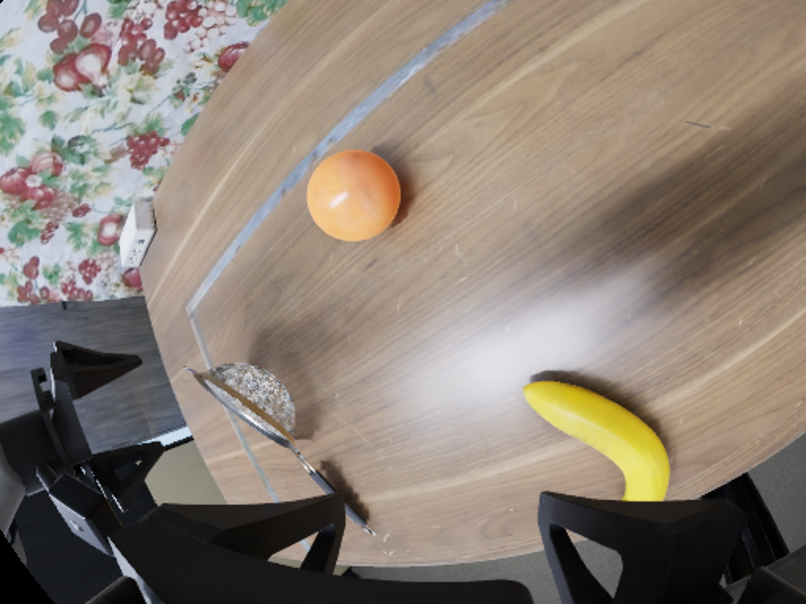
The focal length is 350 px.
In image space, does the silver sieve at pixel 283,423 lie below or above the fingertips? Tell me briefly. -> In the image, the silver sieve at pixel 283,423 is above the fingertips.
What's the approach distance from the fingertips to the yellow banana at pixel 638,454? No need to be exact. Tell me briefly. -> Looks like 4 in.
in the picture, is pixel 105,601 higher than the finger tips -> No.
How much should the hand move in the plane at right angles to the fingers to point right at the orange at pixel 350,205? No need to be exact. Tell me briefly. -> Move 2 in to the left and 6 in up.
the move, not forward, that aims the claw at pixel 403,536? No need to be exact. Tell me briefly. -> Approximately 2 in to the left and 8 in down.
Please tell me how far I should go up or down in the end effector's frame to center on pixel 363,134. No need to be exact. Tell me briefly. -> Nudge it 9 in up.
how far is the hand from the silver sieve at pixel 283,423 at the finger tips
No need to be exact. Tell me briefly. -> Roughly 11 in.
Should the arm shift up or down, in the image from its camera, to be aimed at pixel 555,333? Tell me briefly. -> It's up.
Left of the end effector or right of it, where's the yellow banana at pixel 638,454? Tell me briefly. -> I'd say right.
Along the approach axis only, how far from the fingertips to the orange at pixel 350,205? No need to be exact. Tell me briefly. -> Around 5 in forward.
